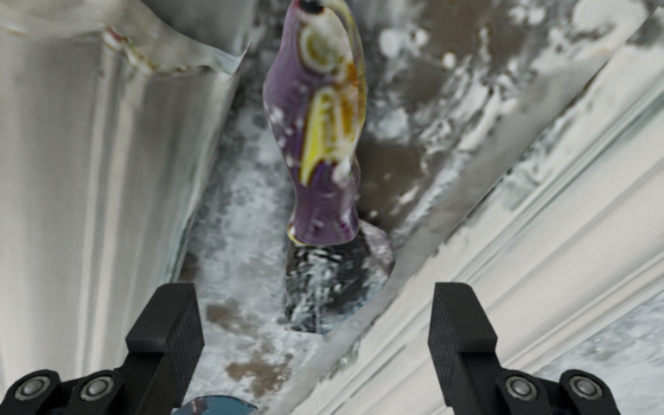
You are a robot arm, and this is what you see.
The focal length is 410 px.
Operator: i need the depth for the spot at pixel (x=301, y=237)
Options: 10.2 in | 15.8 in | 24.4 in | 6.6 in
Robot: 6.6 in
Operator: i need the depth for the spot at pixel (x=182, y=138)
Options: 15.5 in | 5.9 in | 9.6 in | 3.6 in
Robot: 5.9 in
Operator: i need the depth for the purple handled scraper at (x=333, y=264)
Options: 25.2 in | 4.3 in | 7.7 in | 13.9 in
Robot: 7.7 in
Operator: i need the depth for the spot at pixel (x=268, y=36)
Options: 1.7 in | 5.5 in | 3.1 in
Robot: 5.5 in
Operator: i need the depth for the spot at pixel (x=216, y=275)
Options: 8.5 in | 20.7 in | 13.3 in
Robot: 8.5 in
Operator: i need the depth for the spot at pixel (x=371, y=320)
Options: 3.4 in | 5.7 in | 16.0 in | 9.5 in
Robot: 9.5 in
